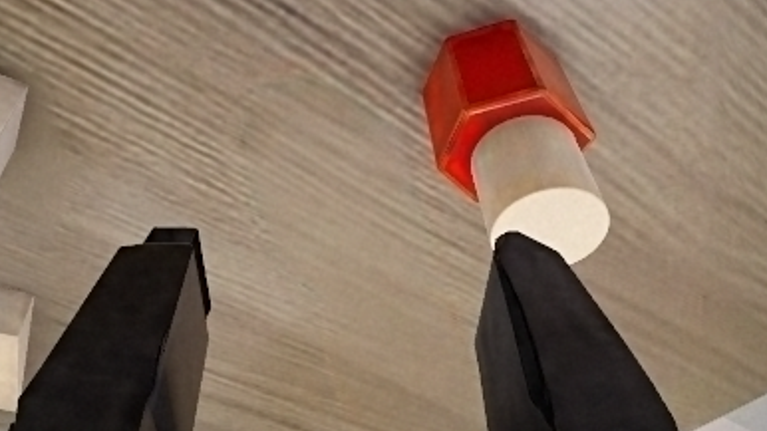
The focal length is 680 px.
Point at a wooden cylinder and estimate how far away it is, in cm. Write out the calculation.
Location: (525, 169)
Edges: (480, 207), (593, 177)
Apparent size = √((593 − 480)² + (207 − 177)²) = 117 px
Physical size ≈ 2.8 cm
Distance = focal length × physical size / apparent size = 680 × 2.8 / 117 = 16.3 cm
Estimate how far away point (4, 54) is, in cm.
21.1
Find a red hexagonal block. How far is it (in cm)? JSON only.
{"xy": [465, 104], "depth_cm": 18.0}
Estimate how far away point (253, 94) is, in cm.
22.2
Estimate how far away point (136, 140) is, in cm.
23.4
